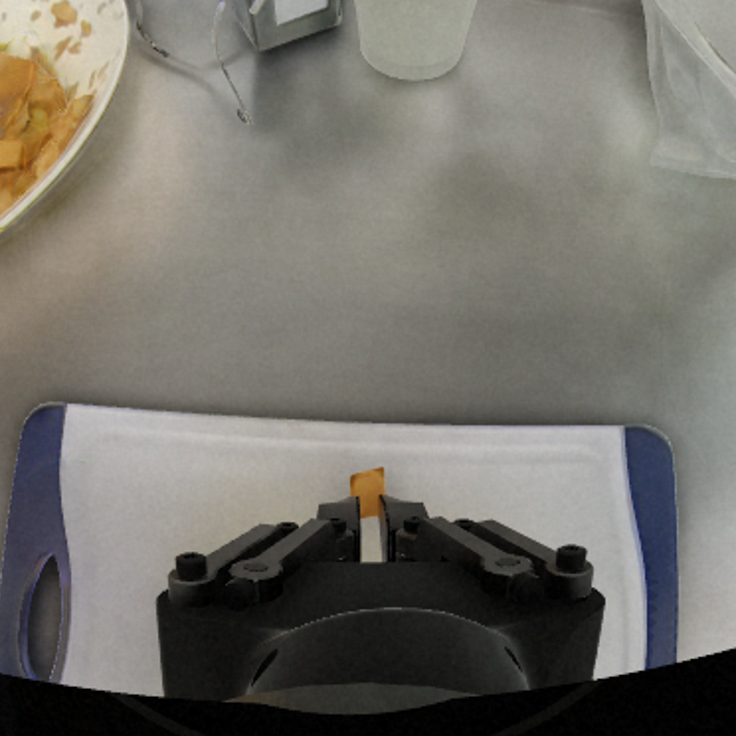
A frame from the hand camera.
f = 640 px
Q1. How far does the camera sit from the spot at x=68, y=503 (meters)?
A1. 0.250 meters

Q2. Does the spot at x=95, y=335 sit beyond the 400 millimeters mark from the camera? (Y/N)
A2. N

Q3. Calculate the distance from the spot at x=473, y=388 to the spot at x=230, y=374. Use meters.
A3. 0.109 meters

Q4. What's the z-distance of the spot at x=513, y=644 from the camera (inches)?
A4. 4.1 inches

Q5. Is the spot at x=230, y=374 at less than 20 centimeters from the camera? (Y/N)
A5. N

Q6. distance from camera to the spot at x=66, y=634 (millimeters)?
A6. 232 millimeters

